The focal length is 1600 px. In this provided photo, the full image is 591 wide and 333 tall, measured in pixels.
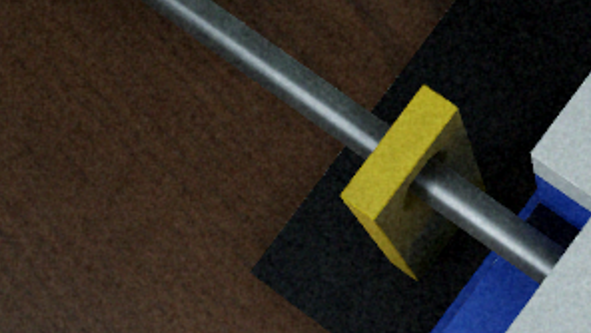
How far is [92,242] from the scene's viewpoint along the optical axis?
0.380 metres

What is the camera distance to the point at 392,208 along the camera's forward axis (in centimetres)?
29.7

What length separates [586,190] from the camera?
10.69 inches

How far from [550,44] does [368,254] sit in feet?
0.209

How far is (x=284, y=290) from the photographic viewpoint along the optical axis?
0.365 meters

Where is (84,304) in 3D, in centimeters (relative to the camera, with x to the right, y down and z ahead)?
(-4.9, 3.2, 37.7)

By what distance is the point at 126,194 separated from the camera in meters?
0.381

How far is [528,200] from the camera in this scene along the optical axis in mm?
359

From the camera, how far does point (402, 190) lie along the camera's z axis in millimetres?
295

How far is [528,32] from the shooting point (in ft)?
1.206

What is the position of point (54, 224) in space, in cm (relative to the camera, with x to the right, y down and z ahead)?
(-5.7, 1.4, 38.3)

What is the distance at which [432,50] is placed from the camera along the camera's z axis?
14.60 inches

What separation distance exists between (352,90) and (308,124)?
0.013m

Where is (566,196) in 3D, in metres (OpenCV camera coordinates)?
(0.049, 0.005, 0.288)

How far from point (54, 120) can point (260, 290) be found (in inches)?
2.62

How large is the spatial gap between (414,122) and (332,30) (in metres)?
0.092
